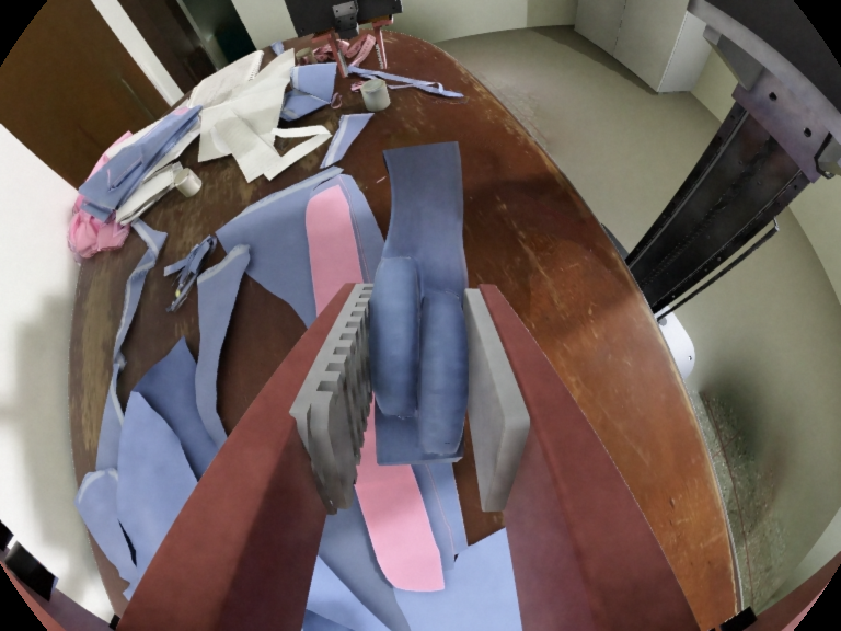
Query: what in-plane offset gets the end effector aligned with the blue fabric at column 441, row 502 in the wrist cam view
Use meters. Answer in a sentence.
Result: Getting the TCP in line with the blue fabric at column 441, row 502 takes 0.018 m right and 0.234 m down.
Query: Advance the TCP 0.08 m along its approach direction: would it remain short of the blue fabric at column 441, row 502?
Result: yes
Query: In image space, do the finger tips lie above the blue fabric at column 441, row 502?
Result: Yes.
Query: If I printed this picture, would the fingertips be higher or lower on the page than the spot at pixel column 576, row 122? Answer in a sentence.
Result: In the picture, the fingertips appear lower than the spot at pixel column 576, row 122.
